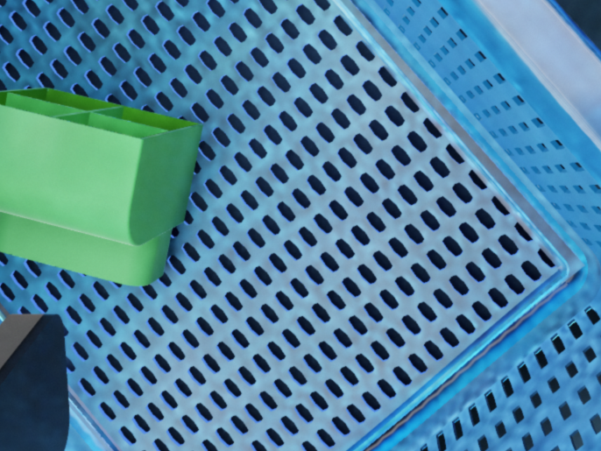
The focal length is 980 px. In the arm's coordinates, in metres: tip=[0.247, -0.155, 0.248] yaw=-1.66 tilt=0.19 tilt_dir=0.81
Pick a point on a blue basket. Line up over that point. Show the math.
Blue basket: pixel (550, 73)
Spot straight below the gripper: (431, 185)
Offset right in the image: about 0.036 m
Offset up in the image: about 0.041 m
Image right, in the arm's axes = (cos(yaw), sin(yaw)) = (cos(-1.66), sin(-1.66)) = (-0.089, -0.996)
Image up, in the arm's axes = (-sin(yaw), cos(yaw)) = (0.996, -0.089)
Move = offset right * image right + offset up * image up = 0.036 * (-0.089, -0.996) + 0.041 * (0.996, -0.089) = (0.038, -0.040) m
Goal = tip + move = (0.247, -0.155) + (0.038, -0.040) = (0.285, -0.195) m
Length of the move = sqrt(0.038^2 + (-0.040)^2) = 0.055 m
Lined up already (within 0.02 m)? 0.055 >= 0.02, so no
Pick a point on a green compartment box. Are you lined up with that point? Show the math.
Green compartment box: pixel (22, 145)
Spot straight below the gripper: (431, 185)
Offset right in the image: about -0.121 m
Offset up in the image: about 0.019 m
Image right, in the arm's axes = (cos(yaw), sin(yaw)) = (cos(-1.66), sin(-1.66)) = (-0.089, -0.996)
Image up, in the arm's axes = (-sin(yaw), cos(yaw)) = (0.996, -0.089)
Move = offset right * image right + offset up * image up = -0.121 * (-0.089, -0.996) + 0.019 * (0.996, -0.089) = (0.030, 0.119) m
Goal = tip + move = (0.247, -0.155) + (0.030, 0.119) = (0.277, -0.036) m
Length of the move = sqrt(0.030^2 + 0.119^2) = 0.123 m
Lined up (within 0.02 m)? 0.123 >= 0.02, so no
